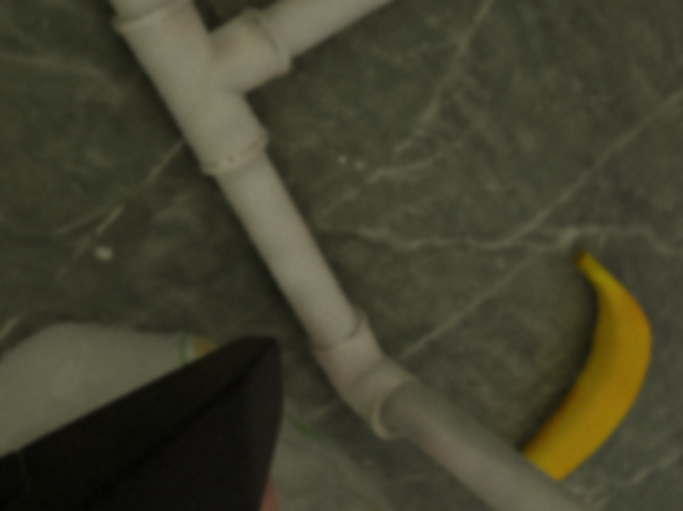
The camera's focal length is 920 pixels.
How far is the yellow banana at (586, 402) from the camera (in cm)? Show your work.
Physical size ≈ 12.7 cm
Edge pixels: (567, 474), (619, 281)
Size in the image = √((619 − 567)² + (474 − 281)²) = 200 px
Distance = focal length × physical size ÷ size in the image = 920 × 12.7 ÷ 200 = 58.4 cm
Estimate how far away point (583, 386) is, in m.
0.598
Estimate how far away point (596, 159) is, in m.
0.585
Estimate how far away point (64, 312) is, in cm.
39.9
